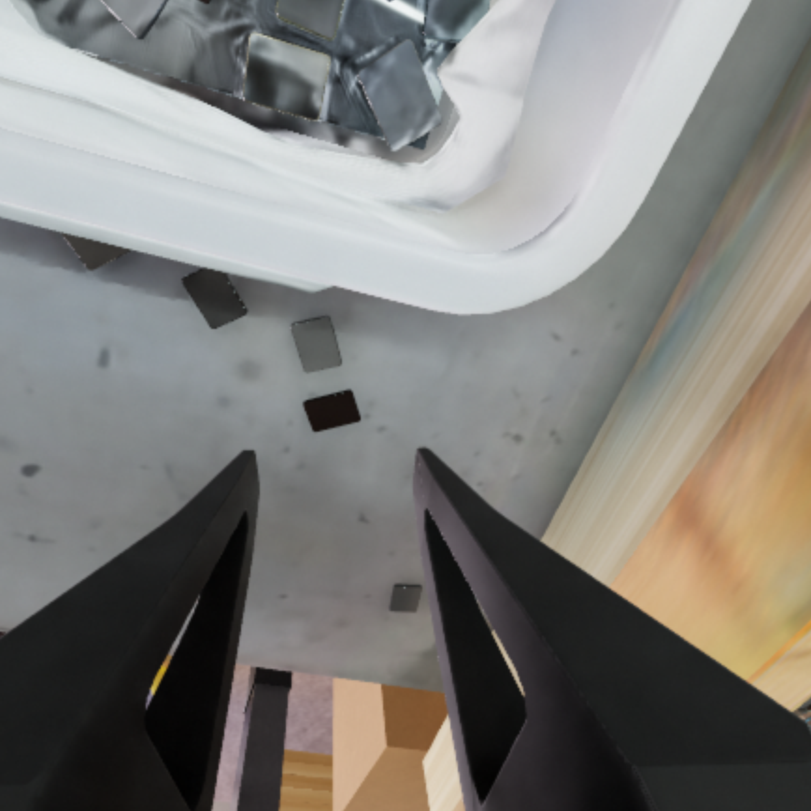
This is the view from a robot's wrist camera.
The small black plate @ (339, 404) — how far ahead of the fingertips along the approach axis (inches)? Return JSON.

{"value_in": 1.7}

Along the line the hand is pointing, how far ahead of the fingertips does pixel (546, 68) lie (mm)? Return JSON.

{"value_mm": 17}

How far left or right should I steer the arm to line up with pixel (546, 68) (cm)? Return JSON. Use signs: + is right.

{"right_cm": 4.1}

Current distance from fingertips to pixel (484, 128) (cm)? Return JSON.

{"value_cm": 8.6}

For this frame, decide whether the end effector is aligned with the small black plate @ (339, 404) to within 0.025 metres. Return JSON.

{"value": true}

